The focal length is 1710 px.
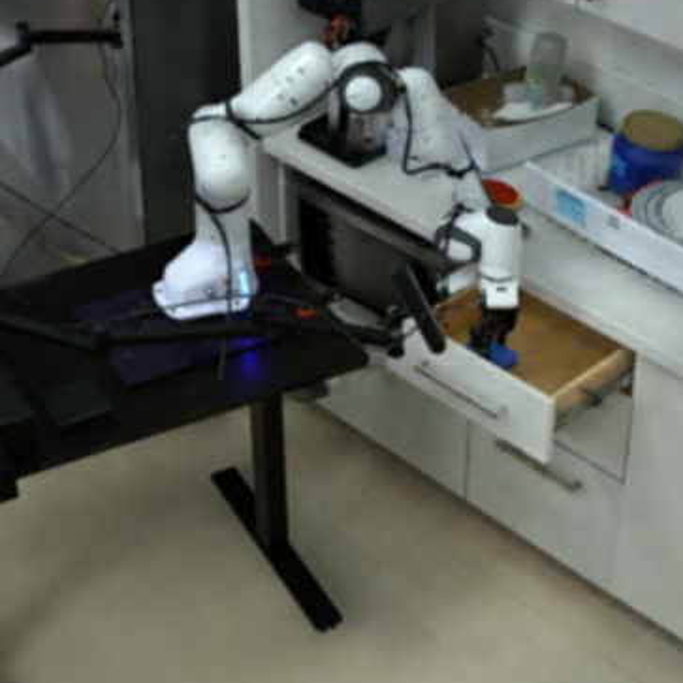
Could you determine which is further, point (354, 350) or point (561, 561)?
point (561, 561)

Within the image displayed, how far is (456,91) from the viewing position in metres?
4.122

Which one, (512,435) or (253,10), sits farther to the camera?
(253,10)

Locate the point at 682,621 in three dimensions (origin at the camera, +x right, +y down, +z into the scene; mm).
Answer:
(766, 630, 3852)

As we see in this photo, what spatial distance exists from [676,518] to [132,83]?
1.566 metres

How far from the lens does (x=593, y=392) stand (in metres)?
3.585

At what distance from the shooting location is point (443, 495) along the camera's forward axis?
173.91 inches

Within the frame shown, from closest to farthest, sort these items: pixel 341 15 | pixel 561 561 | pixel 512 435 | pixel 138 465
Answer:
pixel 512 435 < pixel 341 15 < pixel 561 561 < pixel 138 465

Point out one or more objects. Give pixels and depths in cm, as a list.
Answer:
- drawer (582, 512): 394.5 cm
- long white panel (572, 213): 375.7 cm

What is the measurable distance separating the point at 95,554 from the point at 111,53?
124.6 centimetres

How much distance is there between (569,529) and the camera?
4009 millimetres

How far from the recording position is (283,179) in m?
4.287

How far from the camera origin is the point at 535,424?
3470 mm

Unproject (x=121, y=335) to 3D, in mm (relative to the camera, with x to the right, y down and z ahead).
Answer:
(-374, -10, 2909)

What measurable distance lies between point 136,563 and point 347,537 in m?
0.529

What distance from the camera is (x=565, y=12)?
4.159 meters

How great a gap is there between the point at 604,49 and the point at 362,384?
102.7cm

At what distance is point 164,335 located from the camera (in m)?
2.912
